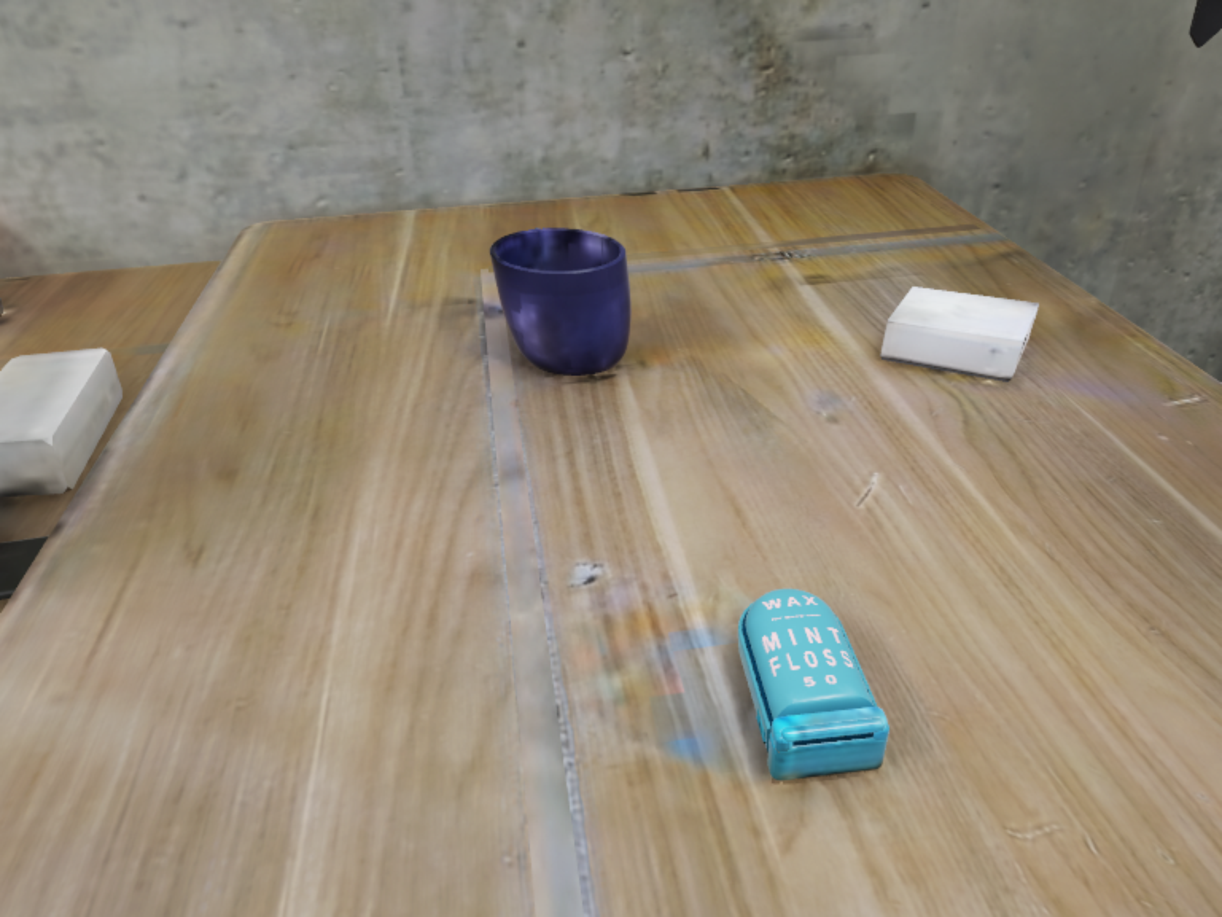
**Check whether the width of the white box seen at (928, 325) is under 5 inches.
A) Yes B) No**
A)

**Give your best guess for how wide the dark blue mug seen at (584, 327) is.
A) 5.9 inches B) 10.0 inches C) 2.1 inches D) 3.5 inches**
D)

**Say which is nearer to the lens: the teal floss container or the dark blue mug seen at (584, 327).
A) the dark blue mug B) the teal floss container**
B)

